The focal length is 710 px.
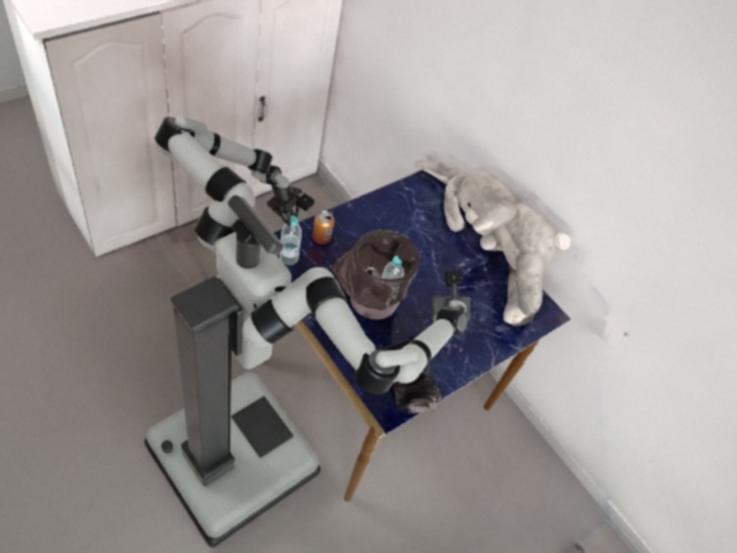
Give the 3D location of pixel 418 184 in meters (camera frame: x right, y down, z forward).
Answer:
(0.191, -0.349, 2.729)

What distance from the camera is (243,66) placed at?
2890 mm

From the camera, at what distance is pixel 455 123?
271.9 cm

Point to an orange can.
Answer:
(325,220)

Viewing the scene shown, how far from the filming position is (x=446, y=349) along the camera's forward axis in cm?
231.8

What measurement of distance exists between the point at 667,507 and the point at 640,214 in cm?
114.7

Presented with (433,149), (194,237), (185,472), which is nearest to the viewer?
(185,472)

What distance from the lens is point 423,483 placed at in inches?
112.28

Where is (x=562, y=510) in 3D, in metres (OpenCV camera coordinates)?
(0.781, 0.943, 2.879)

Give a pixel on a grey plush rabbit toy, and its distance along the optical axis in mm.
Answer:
(516, 225), 2436 mm

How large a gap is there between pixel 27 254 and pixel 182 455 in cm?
128.1

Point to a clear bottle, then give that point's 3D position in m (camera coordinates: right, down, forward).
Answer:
(290, 255), at (-0.256, -0.070, 2.355)

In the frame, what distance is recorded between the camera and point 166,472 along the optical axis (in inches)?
102.67

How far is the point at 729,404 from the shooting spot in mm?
2182

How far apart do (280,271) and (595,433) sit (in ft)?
5.367

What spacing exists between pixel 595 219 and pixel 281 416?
1344 mm

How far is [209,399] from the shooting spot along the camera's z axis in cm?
205.7

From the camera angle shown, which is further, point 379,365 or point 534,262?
point 534,262

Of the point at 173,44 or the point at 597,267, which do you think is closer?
the point at 597,267

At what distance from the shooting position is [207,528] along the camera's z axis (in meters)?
2.446
